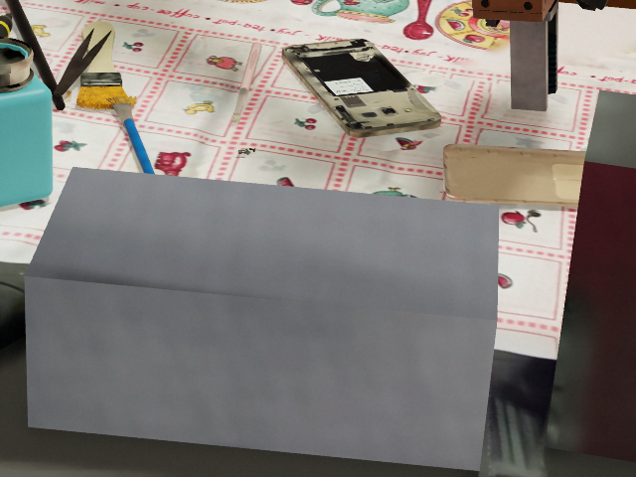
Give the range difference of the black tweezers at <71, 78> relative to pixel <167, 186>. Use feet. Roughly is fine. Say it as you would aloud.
one foot
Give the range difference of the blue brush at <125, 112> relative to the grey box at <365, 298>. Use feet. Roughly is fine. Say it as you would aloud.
one foot
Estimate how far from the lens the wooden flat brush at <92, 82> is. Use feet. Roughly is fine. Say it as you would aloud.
four feet
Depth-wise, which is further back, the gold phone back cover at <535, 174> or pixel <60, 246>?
the gold phone back cover at <535, 174>
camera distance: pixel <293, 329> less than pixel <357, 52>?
yes
